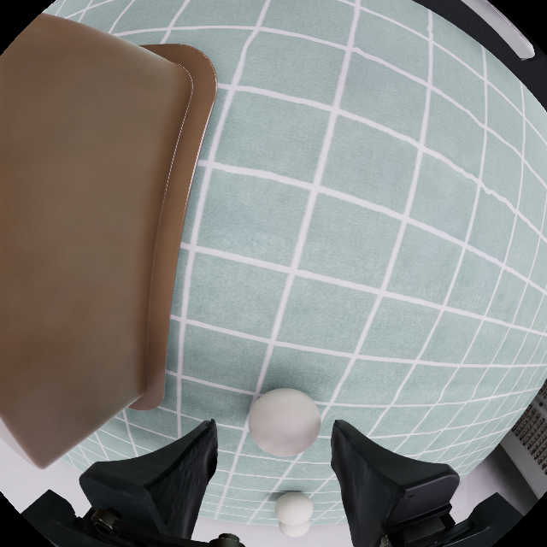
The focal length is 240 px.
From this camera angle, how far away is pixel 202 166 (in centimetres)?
9.8

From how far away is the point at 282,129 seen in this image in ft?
0.308

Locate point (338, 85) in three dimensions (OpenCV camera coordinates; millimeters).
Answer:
(30, -88, 87)

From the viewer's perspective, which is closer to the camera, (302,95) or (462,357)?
(302,95)

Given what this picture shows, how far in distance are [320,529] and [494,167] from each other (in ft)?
1.666

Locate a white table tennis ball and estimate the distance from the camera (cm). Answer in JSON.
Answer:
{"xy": [280, 415], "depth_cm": 10.1}

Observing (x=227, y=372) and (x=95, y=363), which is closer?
(x=95, y=363)

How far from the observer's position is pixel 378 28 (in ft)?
0.240

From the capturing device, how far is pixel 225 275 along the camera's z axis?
0.112 m

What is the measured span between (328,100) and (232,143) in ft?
0.161

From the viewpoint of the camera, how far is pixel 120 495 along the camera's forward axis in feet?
0.105

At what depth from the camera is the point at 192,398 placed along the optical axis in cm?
13.5

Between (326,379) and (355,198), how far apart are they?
10.0 cm

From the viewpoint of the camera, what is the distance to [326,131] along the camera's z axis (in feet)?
0.307

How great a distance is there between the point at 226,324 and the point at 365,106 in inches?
5.08

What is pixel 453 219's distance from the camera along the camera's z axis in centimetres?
10.4

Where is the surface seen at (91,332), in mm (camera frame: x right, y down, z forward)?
(-73, 24, 75)
